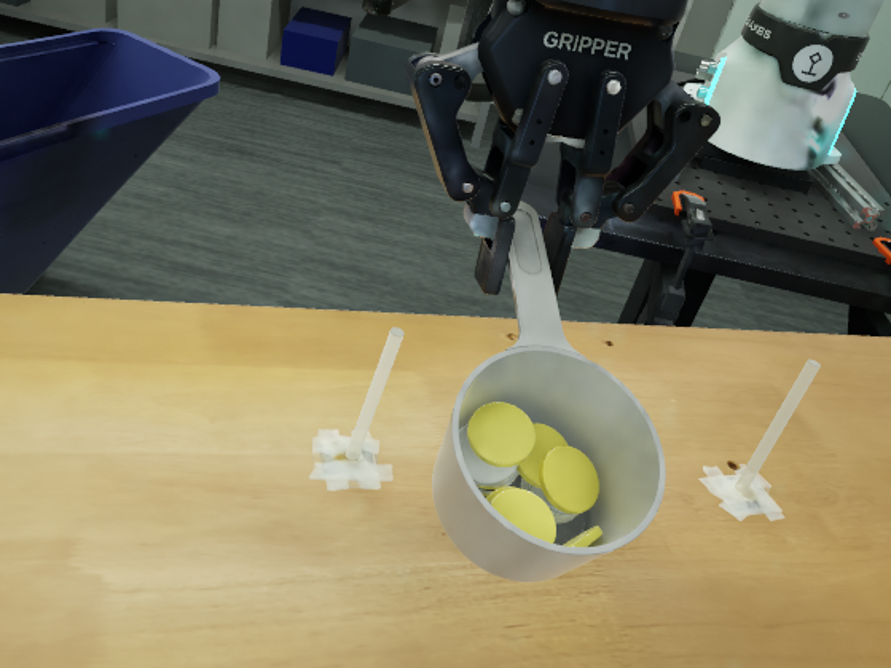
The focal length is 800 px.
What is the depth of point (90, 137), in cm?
114.5
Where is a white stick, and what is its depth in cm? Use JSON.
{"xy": [365, 412], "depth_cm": 44.8}
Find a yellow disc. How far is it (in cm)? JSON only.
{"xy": [502, 432], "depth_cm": 34.0}
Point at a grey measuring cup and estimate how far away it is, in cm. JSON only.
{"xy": [580, 416], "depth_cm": 34.9}
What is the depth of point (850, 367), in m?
0.662
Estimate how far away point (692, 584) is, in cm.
44.5
